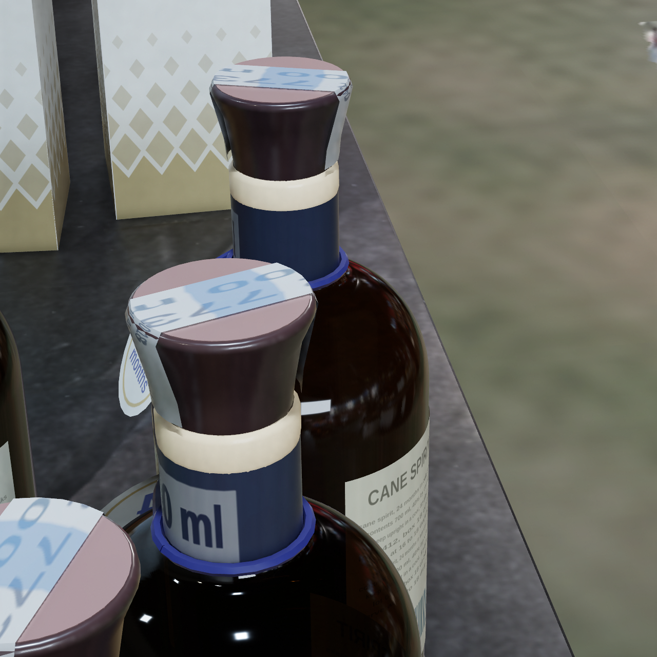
**In this photo, does the surface at (495, 557) lie less than 400 millimetres from the point the shot was taken from? (yes/no)**
no

**What depth does the camera see the surface at (293, 119) at in millimetres? Just the number.**
471

**Is the surface at (195, 281) nearer than 600 millimetres to the camera or not? (yes/no)**
yes

**Please tell me the depth of the surface at (109, 63) as seen from the camera. Answer in millimetres. Just the number.**
923

**The surface at (8, 138) or the surface at (441, 405): which one is nearer the camera?**
surface at (441, 405)

**Tell me the distance between the surface at (172, 210) and the surface at (495, 557). Answer in millimetres. Just the number.**
383

**Please report the distance between the lens and the surface at (172, 210). Answer in millimetres. Just the number.**
974

